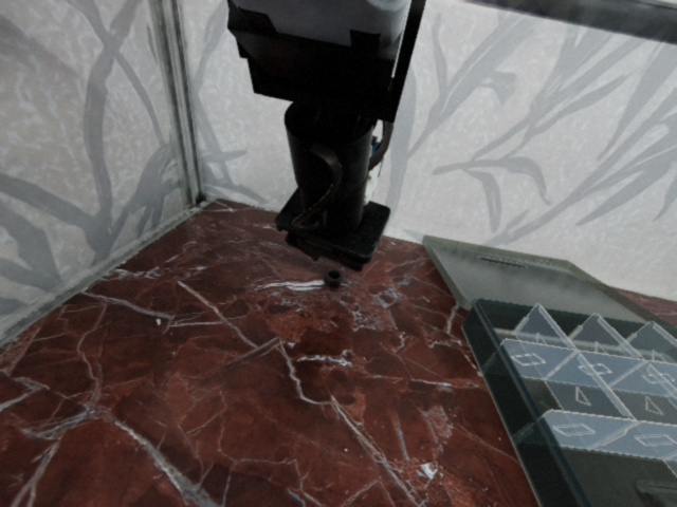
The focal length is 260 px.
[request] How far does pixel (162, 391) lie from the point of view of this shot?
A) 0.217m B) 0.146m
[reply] A) 0.217m
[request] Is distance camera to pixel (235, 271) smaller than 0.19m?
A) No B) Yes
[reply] A) No
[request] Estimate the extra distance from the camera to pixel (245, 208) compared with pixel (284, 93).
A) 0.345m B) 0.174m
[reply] A) 0.345m
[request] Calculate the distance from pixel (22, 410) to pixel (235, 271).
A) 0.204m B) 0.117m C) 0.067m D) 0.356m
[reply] A) 0.204m
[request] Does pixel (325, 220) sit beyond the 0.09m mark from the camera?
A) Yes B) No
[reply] A) Yes
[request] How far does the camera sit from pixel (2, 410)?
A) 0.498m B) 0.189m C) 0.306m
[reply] B) 0.189m
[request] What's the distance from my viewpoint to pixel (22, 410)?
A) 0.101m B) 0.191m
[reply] B) 0.191m
